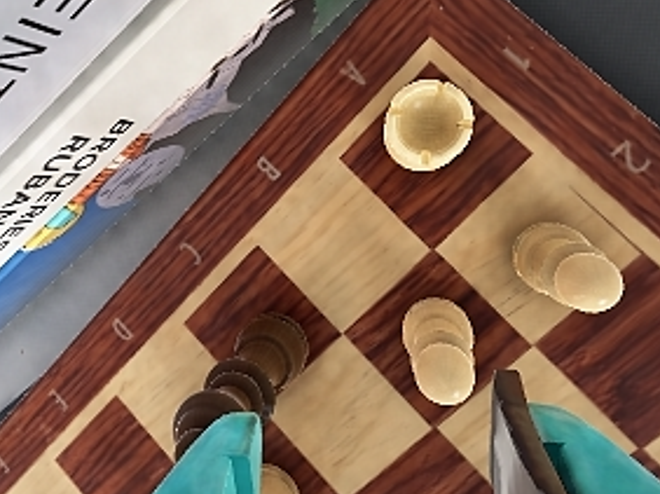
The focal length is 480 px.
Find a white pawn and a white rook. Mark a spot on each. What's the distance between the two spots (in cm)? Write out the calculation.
White pawn: pixel (576, 275), depth ≈ 8.0 cm
White rook: pixel (415, 127), depth ≈ 8.1 cm
Difference across the image ≈ 3.7 cm
Depth difference = 8.1 - 8.0 = 0.1 cm
Straight-line distance = √(difference across the image² + depth difference²) = √(3.7² + 0.1²) = 3.7 cm
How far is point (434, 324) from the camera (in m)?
0.104
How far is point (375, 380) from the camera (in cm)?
11.8
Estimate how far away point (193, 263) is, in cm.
12.7
